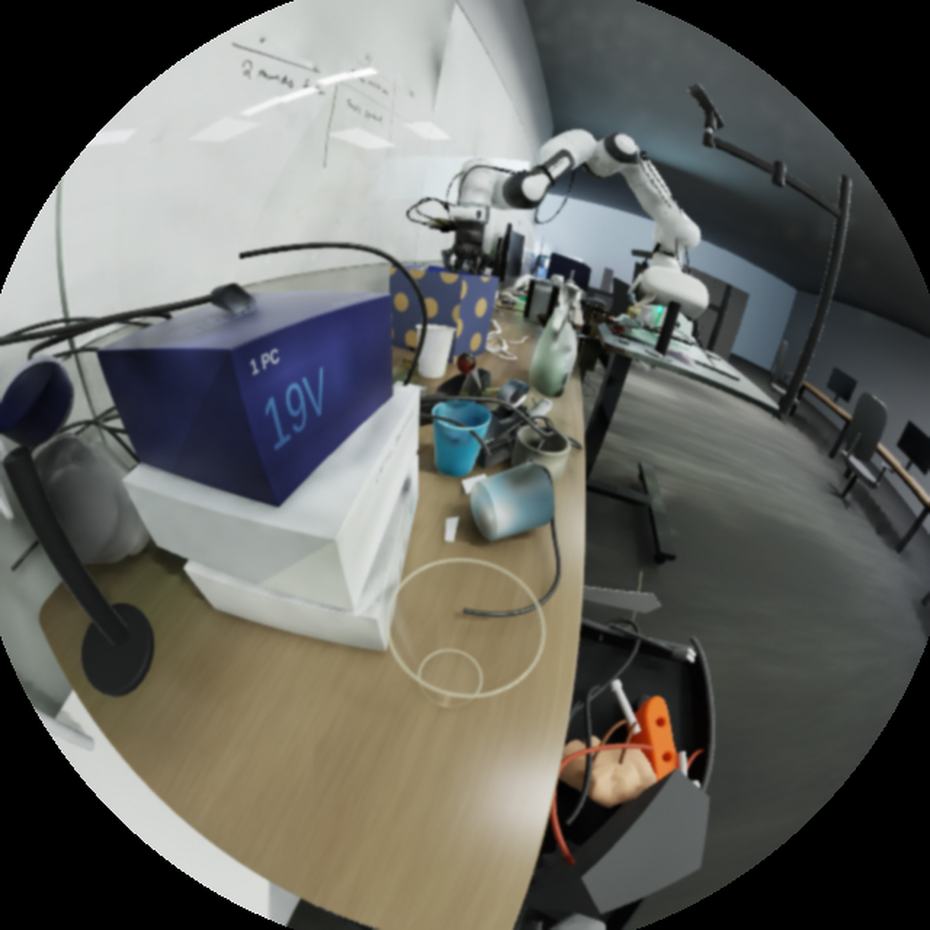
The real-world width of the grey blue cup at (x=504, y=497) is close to 10 centimeters.
